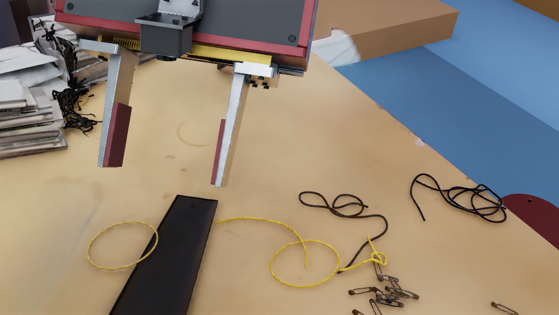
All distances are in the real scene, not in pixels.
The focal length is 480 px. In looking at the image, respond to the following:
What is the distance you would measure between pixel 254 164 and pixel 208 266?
0.119 m

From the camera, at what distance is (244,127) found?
1.582 ft

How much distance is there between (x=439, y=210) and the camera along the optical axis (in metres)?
0.412

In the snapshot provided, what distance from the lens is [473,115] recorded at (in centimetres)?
189.9

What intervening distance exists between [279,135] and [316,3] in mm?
187

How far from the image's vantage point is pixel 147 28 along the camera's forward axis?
0.265 metres

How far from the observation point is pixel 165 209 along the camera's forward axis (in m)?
0.390

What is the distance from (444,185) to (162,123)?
0.273m

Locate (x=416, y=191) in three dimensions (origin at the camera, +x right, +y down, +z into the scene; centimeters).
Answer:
(12.1, 3.0, 42.9)

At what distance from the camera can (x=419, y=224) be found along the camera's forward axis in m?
0.398

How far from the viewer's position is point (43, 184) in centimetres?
40.2

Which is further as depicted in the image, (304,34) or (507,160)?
(507,160)

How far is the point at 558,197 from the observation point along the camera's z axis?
61.44 inches

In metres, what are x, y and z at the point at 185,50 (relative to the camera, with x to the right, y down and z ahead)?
(-0.054, -0.061, 0.277)

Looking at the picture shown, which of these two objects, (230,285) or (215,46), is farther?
(230,285)

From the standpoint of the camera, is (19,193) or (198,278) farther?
(19,193)

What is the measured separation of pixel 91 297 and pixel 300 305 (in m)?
0.141

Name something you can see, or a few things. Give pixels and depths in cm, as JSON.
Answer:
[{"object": "loose black string", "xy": [350, 216], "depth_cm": 39.6}]
